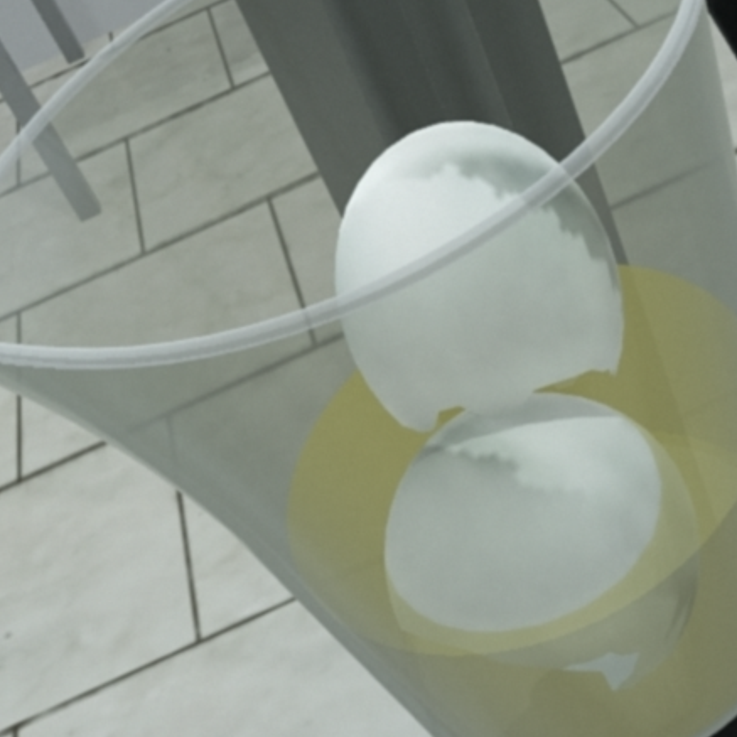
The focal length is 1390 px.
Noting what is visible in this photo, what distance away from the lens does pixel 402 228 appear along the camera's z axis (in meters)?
0.19

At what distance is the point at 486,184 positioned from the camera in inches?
7.57

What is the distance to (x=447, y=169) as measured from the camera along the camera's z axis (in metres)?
0.19

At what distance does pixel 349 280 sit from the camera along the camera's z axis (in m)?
0.20

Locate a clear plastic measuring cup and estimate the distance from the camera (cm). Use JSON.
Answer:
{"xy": [646, 511], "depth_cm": 16.6}

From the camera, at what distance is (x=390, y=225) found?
194 millimetres

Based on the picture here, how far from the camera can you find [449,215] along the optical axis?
191 mm

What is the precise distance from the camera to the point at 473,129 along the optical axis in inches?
7.92
